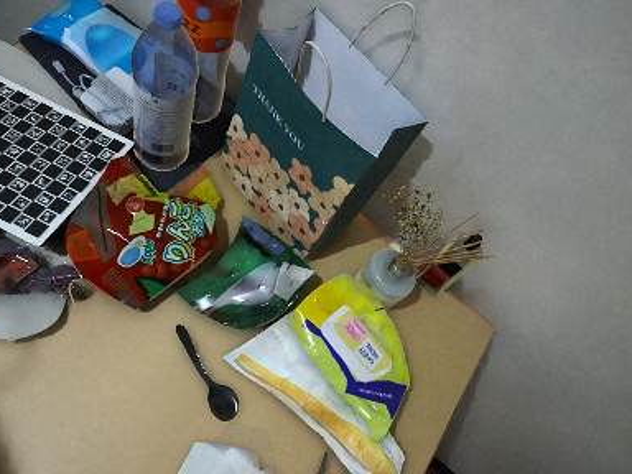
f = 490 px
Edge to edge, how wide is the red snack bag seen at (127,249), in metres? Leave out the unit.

0.16

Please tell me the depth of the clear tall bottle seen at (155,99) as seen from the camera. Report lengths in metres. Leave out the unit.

0.61

